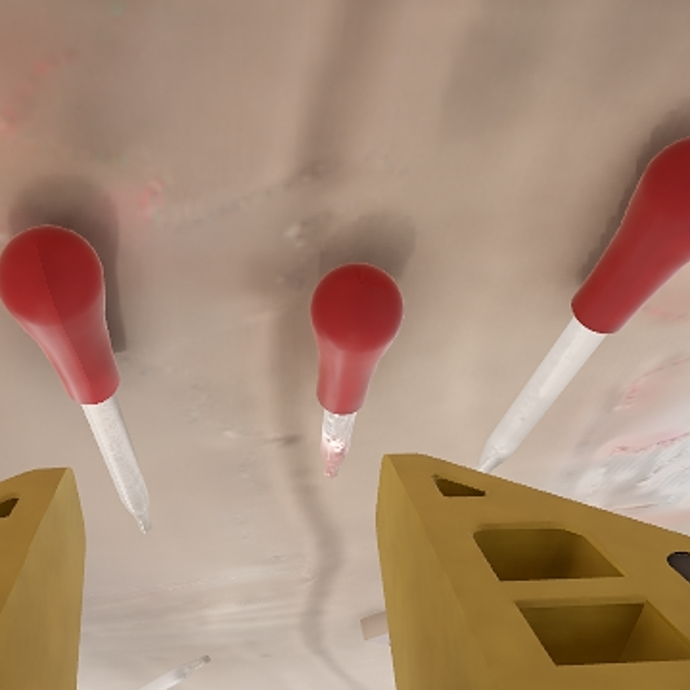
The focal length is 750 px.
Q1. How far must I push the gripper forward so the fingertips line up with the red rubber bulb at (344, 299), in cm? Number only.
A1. 3.2

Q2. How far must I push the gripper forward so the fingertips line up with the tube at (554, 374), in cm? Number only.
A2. 5.0

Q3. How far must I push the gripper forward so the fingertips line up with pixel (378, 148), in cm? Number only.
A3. 3.8

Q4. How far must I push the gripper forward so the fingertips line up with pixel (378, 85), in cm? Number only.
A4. 3.4

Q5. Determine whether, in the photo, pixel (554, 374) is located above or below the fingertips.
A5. above

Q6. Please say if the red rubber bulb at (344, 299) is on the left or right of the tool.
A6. right

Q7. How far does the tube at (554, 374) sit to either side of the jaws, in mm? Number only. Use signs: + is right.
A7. +67

